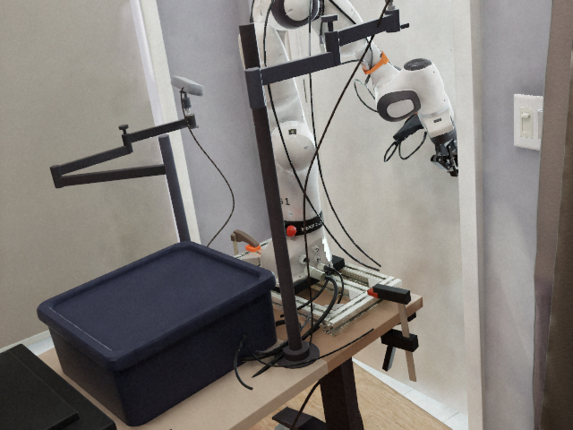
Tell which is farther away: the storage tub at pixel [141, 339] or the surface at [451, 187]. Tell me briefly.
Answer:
The surface at [451, 187] sits farther back.
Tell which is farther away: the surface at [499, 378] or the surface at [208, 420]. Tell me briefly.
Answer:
The surface at [499, 378] sits farther back.
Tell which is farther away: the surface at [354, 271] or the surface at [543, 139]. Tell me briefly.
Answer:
The surface at [354, 271] sits farther back.
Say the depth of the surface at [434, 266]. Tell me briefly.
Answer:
Looks like 2.13 m.
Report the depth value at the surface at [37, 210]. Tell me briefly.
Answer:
Estimated at 2.11 m.
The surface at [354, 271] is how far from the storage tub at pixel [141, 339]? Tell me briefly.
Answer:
Straight line: 0.63 m.
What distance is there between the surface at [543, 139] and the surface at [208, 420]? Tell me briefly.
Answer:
Roughly 0.89 m.
